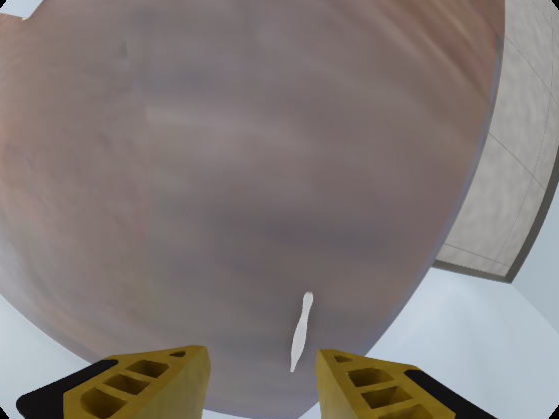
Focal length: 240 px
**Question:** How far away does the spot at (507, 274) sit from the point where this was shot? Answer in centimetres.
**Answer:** 108.0 cm from the camera.

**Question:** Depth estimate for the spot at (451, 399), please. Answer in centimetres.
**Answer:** It's 3.1 cm away.

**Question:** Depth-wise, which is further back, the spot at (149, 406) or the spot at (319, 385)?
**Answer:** The spot at (319, 385), I'd say.

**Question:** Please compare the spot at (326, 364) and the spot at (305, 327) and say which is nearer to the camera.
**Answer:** Looks like the spot at (326, 364).

